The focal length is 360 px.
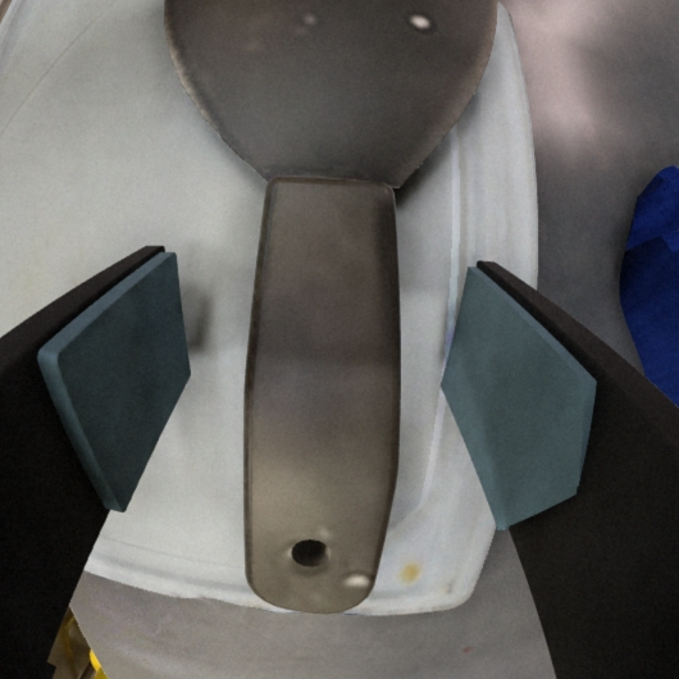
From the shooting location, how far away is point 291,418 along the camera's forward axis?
6.7 centimetres

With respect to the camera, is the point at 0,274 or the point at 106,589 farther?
the point at 106,589

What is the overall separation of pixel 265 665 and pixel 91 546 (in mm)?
133

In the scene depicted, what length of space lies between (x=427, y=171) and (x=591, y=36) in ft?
0.370

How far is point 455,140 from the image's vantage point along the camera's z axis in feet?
0.261

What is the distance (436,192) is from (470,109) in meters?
0.028

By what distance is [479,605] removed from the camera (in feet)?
0.362

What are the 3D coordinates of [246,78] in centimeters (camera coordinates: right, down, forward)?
(-2.0, -5.8, 6.5)

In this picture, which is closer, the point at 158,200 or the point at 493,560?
the point at 158,200

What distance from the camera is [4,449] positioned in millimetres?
23

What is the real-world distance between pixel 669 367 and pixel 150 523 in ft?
0.562

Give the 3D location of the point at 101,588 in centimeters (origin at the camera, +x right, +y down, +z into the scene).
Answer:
(-9.2, 10.5, 10.0)

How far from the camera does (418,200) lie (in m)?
0.080

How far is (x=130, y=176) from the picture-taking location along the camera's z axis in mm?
74

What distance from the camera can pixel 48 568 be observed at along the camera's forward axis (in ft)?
0.087

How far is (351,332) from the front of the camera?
65 millimetres

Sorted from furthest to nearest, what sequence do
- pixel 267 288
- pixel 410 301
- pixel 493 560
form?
pixel 493 560, pixel 410 301, pixel 267 288
